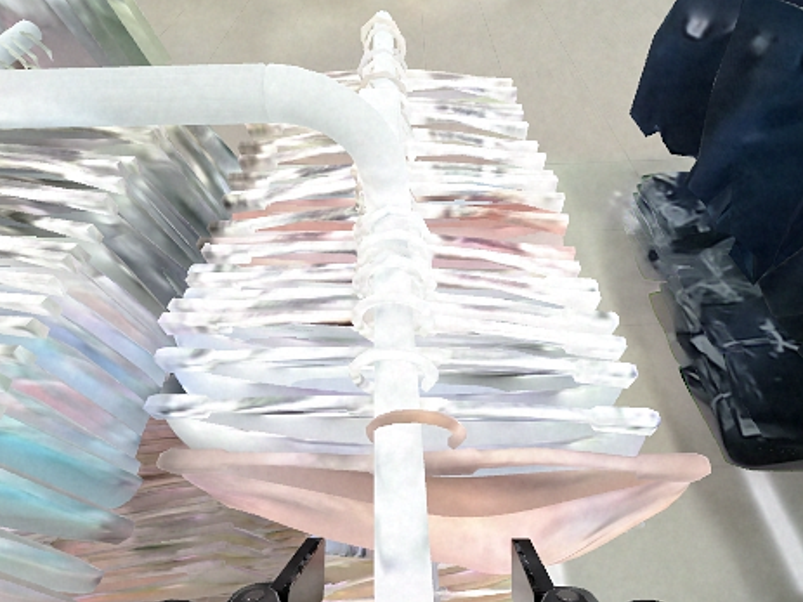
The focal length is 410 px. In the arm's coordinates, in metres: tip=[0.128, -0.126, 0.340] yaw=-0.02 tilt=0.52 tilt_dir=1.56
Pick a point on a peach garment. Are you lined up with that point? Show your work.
Peach garment: at (646, 486)
Where the gripper would land: (432, 594)
Gap right in the image ~ 0.116 m
Gap up in the image ~ 0.036 m
Image right, in the arm's axes = (cos(yaw), sin(yaw)) = (cos(-0.02), sin(-0.02)) = (1.000, -0.020)
Image up, in the arm's axes = (-sin(yaw), cos(yaw)) = (0.020, 1.000)
Move = gap right * image right + gap up * image up = 0.116 * (1.000, -0.020) + 0.036 * (0.020, 1.000) = (0.117, 0.034) m
New position = tip + move = (0.128, -0.126) + (0.117, 0.034) = (0.245, -0.092) m
Length of the move = sqrt(0.117**2 + 0.034**2) = 0.122 m
Lined up (within 0.02 m)? 0.122 >= 0.02, so no
